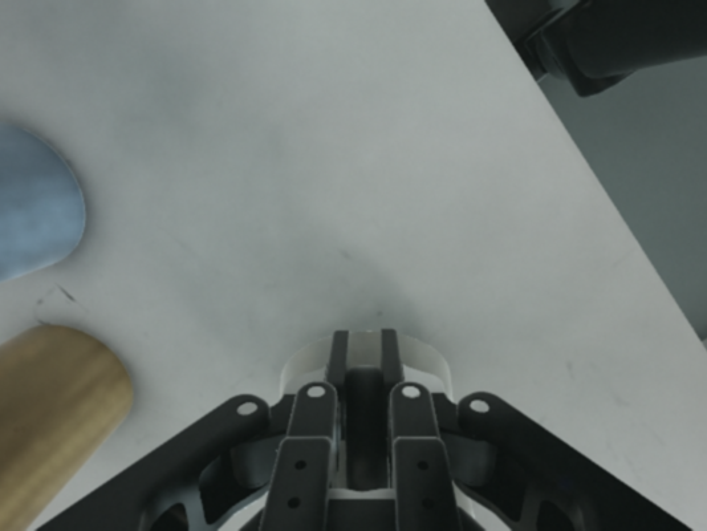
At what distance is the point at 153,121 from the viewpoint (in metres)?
0.20

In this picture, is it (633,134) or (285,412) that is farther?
(633,134)

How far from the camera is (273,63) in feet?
0.62

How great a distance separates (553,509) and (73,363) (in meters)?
0.24

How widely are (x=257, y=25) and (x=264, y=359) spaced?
0.18 meters

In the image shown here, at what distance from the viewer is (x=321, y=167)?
20.4cm

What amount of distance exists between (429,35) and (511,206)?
90mm

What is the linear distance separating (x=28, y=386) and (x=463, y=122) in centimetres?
24.9

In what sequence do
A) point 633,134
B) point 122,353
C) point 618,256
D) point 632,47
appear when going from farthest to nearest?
point 633,134 → point 632,47 → point 122,353 → point 618,256

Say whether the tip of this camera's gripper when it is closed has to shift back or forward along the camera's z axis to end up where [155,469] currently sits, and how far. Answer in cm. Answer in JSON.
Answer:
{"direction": "back", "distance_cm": 6.9}

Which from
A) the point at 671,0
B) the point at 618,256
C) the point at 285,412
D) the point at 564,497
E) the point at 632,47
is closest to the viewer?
the point at 564,497

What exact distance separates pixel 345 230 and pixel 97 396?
16.7cm

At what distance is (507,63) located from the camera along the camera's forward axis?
0.592 ft

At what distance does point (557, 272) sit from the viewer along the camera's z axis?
0.696ft

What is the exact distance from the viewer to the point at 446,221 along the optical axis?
0.21 metres

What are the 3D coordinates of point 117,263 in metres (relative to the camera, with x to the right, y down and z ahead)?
(-0.133, -0.001, 0.233)

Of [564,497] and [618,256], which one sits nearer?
[564,497]

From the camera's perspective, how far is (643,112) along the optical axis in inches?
32.20

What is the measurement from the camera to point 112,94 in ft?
0.66

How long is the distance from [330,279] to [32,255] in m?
0.14

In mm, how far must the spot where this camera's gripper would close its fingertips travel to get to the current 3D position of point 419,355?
39

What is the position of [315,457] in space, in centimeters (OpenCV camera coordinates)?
(-0.8, 4.2, 8.8)

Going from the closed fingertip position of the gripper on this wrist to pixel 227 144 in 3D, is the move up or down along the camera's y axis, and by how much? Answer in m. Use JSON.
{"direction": "up", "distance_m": 0.095}

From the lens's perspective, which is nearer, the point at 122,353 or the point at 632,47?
the point at 122,353

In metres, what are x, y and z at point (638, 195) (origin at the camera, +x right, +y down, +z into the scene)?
(0.639, -0.156, 0.875)

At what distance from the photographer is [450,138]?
194 mm

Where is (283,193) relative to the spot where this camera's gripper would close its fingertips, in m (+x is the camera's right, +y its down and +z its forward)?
(-0.041, -0.071, 0.049)
